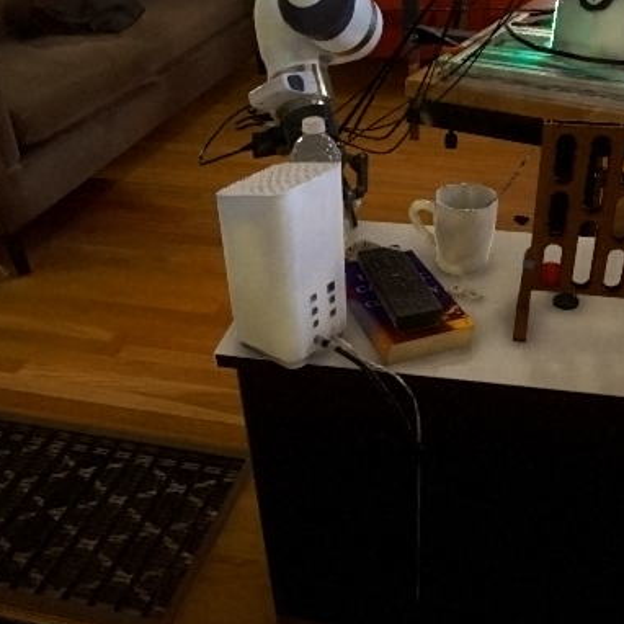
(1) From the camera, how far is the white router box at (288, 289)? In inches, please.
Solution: 32.7
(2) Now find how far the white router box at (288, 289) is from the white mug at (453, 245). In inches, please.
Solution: 11.0
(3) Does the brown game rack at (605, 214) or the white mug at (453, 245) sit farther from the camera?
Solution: white mug
